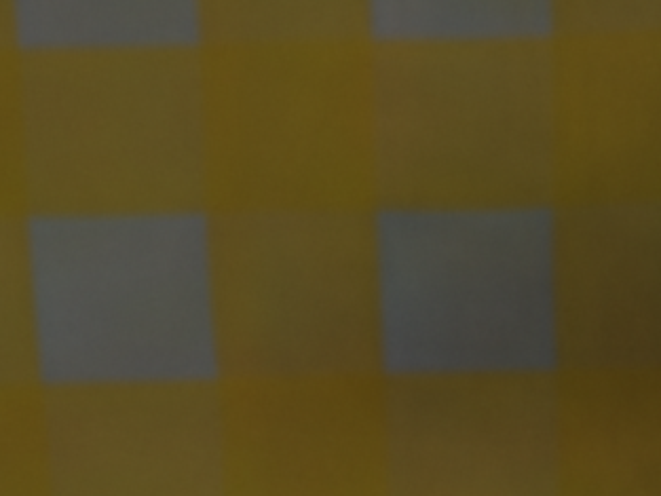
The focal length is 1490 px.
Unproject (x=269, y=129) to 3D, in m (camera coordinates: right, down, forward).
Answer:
(-0.010, -0.019, 0.239)

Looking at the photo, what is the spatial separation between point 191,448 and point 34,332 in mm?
32

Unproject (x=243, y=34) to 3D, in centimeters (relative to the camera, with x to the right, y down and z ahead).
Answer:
(-1.4, -3.4, 23.7)

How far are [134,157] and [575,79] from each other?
72 millimetres

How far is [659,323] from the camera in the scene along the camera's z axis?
0.792 ft

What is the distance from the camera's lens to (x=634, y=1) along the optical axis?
233mm

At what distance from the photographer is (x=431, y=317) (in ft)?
0.797

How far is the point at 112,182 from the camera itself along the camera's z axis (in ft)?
0.792

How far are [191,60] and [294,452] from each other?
6.7cm

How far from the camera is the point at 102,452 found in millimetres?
249

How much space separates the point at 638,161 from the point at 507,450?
52 mm

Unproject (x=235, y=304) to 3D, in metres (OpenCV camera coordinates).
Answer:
(-0.015, 0.009, 0.244)

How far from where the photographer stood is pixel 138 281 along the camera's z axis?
0.244 metres

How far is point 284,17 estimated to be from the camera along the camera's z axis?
0.236 metres

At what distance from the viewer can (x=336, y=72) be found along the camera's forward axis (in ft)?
0.778

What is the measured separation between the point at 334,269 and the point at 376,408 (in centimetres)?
2.4

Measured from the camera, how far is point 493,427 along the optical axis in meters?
0.246

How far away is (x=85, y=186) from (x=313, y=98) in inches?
1.55
